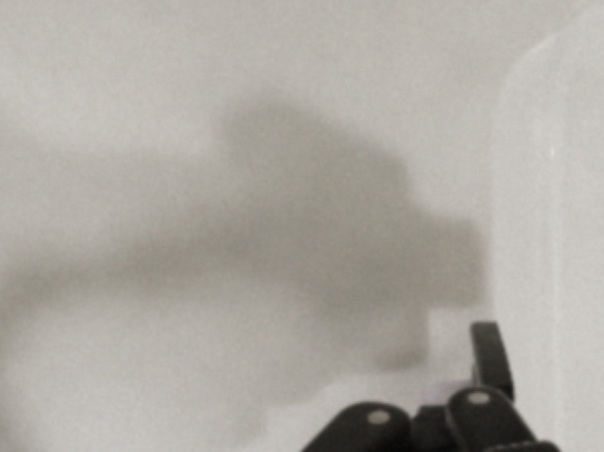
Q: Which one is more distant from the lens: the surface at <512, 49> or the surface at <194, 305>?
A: The surface at <512, 49> is more distant.
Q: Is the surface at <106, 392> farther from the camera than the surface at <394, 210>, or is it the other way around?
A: It's the surface at <394, 210>.
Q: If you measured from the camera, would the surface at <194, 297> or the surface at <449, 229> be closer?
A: The surface at <194, 297> is closer.
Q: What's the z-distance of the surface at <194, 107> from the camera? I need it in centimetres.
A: 14.1 cm.
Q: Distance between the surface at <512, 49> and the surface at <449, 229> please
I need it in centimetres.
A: 6.0 cm
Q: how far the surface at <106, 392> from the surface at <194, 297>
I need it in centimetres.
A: Just about 2.4 cm.
